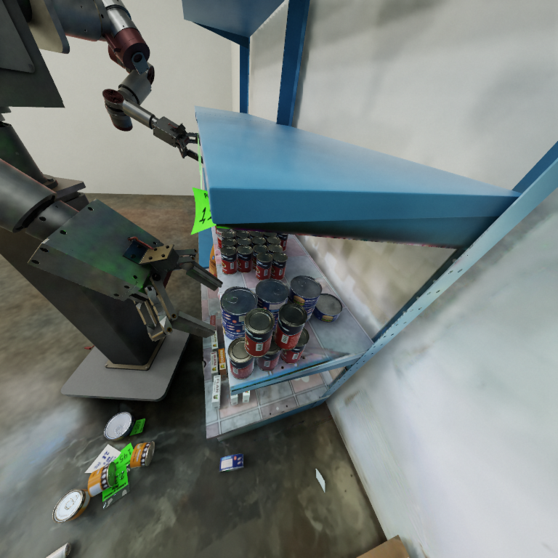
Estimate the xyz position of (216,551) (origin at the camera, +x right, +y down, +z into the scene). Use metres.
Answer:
(-0.194, 0.850, 0.583)

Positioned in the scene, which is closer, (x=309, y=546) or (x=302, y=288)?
(x=302, y=288)

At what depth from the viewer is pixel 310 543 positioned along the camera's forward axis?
2.022 feet

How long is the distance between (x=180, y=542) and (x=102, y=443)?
1.442ft

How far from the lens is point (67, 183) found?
47.8cm

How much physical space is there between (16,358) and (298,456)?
1387 mm

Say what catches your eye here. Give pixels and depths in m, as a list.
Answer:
- green price tag [125,453]: 0.708 m
- sardine can [226,261]: 0.632 m

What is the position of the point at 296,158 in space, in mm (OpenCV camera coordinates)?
(23, -155, 239)

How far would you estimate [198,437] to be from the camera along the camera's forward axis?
0.77 meters

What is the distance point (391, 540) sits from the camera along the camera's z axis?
0.53 m

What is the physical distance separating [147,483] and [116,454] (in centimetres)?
16.5

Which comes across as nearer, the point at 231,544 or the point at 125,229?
the point at 125,229

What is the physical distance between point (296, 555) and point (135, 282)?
987 millimetres

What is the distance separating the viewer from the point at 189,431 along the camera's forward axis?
0.78m

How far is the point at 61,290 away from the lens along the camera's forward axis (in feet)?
1.80

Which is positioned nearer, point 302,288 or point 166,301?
point 166,301

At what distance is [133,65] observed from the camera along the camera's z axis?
58.9cm

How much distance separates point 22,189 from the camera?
0.16 meters
